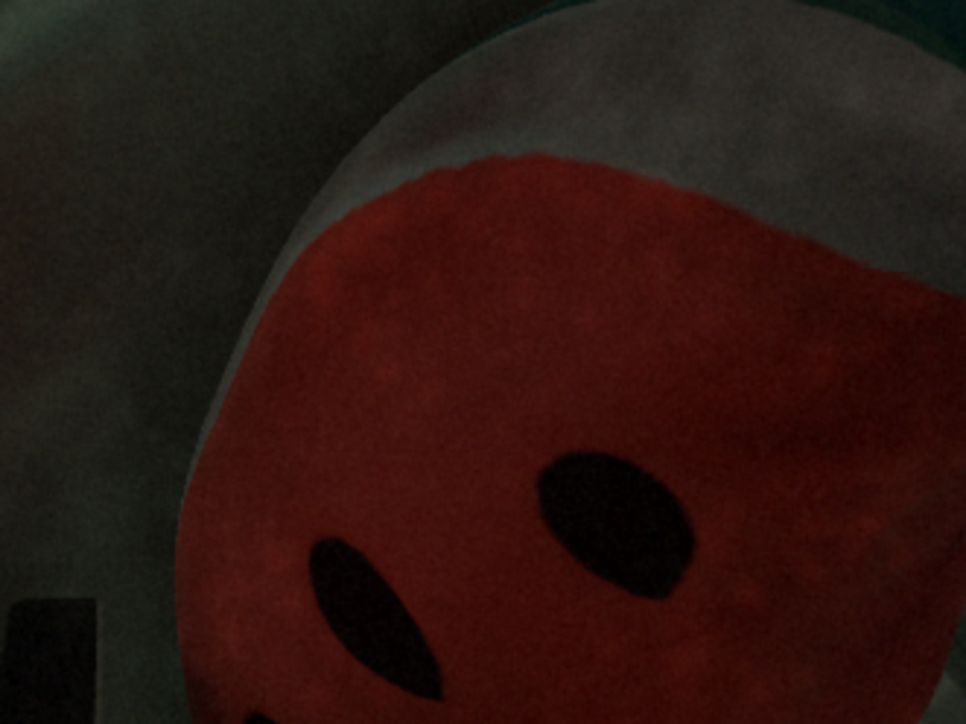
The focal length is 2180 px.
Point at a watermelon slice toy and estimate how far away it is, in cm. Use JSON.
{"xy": [745, 526], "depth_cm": 11.4}
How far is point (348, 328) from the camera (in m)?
0.125
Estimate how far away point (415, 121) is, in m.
0.127
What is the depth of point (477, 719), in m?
0.130
